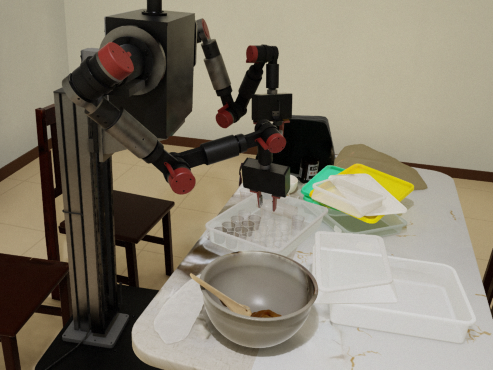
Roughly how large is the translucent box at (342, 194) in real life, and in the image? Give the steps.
Real span ≈ 20.5 cm
Edges: (313, 183), (377, 208)
Span in the image = √((377 - 313)² + (208 - 183)²) = 69 px
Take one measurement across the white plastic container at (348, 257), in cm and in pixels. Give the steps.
Real span ≈ 18.7 cm
Edges: (312, 267), (390, 266)
Span in the image = √((390 - 312)² + (267 - 266)²) = 78 px
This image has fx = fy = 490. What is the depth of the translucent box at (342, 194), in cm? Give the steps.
Depth = focal length × real span / span in the image = 490 × 20.5 / 69 = 145.6 cm
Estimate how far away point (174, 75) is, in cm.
131.0
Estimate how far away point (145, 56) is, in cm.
118.4
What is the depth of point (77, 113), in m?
1.40
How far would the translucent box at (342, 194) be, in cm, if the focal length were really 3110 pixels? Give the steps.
Depth = focal length × real span / span in the image = 3110 × 20.5 / 69 = 924.0 cm
